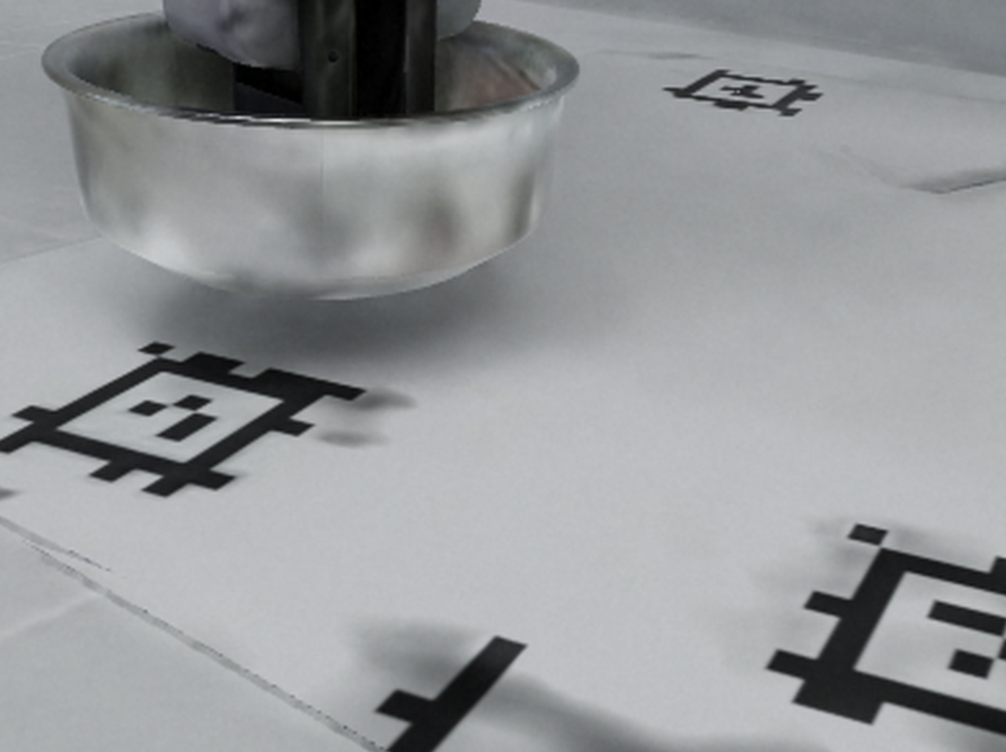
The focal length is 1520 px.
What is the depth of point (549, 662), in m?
0.161
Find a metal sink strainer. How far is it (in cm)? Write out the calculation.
Pixel: (171, 146)
Opposite edges: (72, 150), (553, 165)
Apparent span = √((553 − 72)² + (165 − 150)²) = 481 px
Real span ≈ 6.7 cm
Depth = focal length × real span / apparent span = 1520 × 6.7 / 481 = 21.2 cm
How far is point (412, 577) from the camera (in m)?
0.176
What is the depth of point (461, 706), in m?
0.153
